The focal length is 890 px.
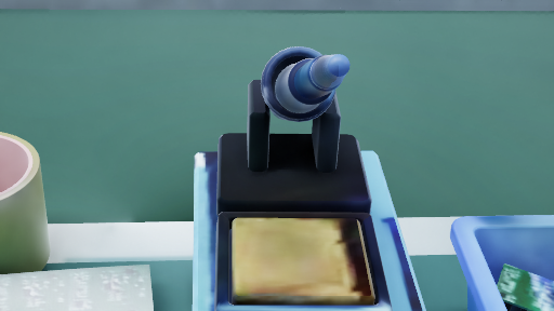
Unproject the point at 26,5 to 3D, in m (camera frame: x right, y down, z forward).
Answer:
(-0.265, -0.158, 0.940)

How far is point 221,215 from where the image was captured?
1.482ft

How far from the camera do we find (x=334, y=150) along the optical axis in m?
0.47

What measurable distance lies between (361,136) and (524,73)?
0.690 feet

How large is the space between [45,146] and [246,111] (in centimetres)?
17.2

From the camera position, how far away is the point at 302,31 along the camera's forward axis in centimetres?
92.0

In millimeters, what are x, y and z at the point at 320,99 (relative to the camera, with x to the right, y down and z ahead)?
(19, -24, 380)

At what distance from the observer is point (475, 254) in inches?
18.60

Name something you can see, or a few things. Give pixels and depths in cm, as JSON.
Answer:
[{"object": "soldering equipment", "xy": [280, 274], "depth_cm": 41.1}, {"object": "blue soldering iron", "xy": [302, 77], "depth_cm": 34.4}]

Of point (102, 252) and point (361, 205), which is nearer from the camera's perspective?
point (361, 205)

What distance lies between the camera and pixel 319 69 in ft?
1.01

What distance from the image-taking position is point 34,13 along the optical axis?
93.3 centimetres

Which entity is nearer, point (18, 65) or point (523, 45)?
point (18, 65)

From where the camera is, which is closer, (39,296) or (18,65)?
(39,296)

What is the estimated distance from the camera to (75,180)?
0.67 m

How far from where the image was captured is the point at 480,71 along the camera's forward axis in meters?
0.86

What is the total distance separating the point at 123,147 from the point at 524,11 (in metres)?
0.51

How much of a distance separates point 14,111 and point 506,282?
1.498 feet
